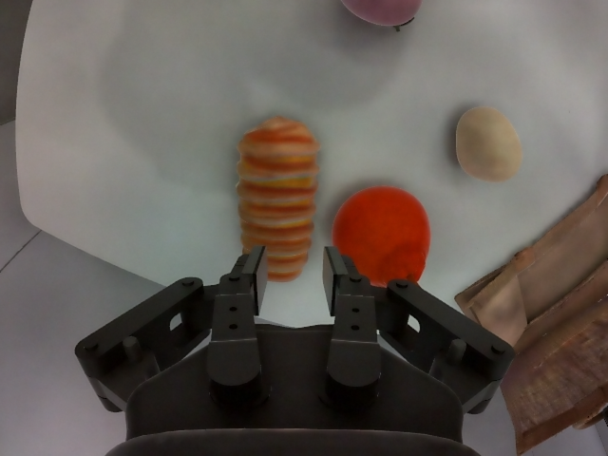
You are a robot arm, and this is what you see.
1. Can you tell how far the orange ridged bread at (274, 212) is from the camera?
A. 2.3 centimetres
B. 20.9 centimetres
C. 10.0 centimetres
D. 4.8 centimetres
B.
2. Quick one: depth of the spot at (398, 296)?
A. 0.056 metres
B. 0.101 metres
B.
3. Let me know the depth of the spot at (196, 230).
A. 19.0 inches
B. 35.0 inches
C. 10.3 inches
C.
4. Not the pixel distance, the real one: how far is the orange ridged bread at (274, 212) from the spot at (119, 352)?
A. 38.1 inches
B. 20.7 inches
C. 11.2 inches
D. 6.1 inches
D.
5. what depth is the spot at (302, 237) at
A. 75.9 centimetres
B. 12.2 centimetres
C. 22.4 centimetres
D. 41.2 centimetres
C.
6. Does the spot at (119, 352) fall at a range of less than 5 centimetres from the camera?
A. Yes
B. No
B.
